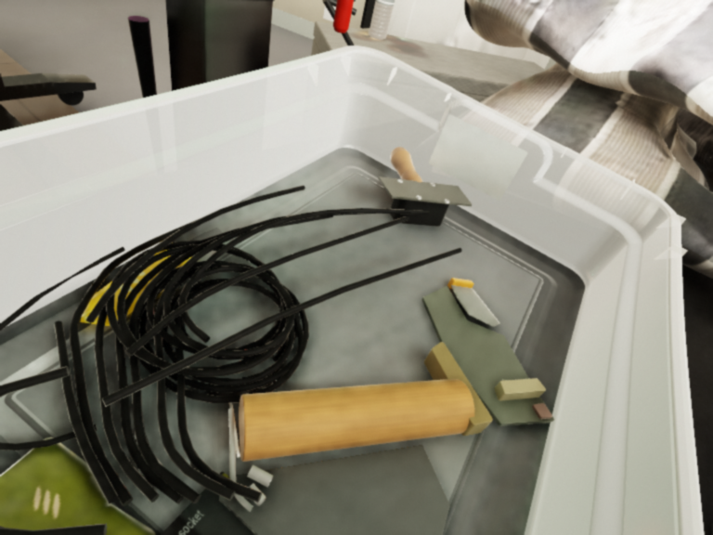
How long would a straight line from the light wooden cylinder located at column 367, row 417 to point column 257, row 218 be?
Approximately 0.239 m.
Give me the direct distance from point column 356, row 440 to point column 286, row 219.
Straight line: 0.189 m.
What's the distance from my viewpoint to point column 257, row 218?
About 0.427 m from the camera.
Depth-wise, which is further back, point column 522, row 362 or the light wooden cylinder located at column 367, row 417?
Point column 522, row 362 is further away.
Nearer to camera: point column 286, row 219, or point column 356, row 440?
Point column 356, row 440.
Depth estimate for point column 414, row 519, please.
It's 0.252 m away.
Which one is less deep in the scene, point column 166, row 338 or point column 540, row 32?
It's point column 166, row 338.
